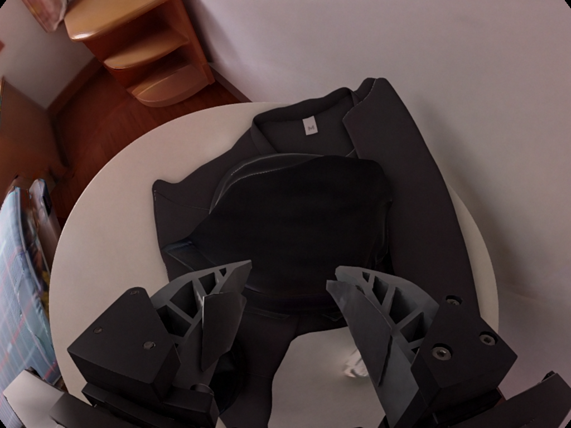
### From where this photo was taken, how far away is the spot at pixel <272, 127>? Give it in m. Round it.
0.31 m.

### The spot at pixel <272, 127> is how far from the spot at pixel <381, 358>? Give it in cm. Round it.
30 cm.

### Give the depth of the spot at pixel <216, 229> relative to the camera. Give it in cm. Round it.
21 cm.

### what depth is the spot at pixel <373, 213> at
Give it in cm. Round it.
24 cm.

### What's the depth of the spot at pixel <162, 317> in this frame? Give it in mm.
65 mm.

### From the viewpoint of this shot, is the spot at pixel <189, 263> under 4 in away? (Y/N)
N.

